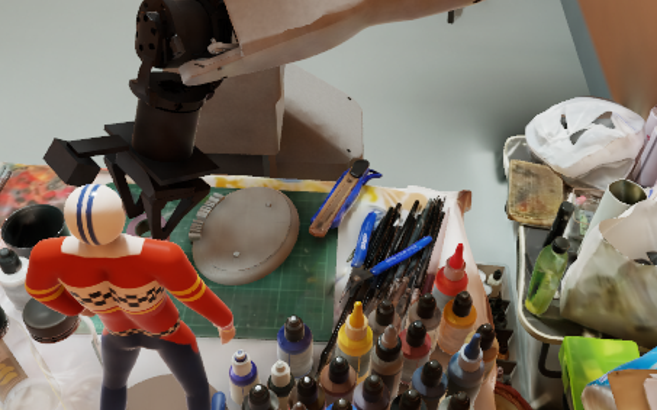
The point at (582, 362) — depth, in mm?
1108
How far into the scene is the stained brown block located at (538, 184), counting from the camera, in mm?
1483
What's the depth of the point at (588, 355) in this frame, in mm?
1118
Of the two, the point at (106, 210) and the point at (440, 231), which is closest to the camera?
point at (106, 210)
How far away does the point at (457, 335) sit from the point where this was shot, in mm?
662
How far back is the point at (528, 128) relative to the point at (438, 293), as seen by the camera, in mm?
899
